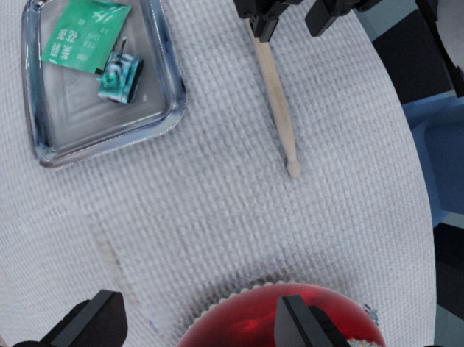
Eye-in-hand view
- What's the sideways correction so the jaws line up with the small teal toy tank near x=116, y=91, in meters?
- Left by 0.092 meters.
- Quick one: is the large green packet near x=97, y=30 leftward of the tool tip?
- Yes.
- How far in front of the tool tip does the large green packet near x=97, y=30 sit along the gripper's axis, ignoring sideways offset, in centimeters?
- Around 16.1 centimeters.
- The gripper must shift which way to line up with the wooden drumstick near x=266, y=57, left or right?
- Right.
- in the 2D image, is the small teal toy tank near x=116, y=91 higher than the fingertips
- Yes.
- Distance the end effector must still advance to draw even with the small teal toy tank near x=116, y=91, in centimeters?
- Around 14.9 centimeters.
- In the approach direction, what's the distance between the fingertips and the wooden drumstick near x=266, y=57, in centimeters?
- Around 15.6 centimeters.
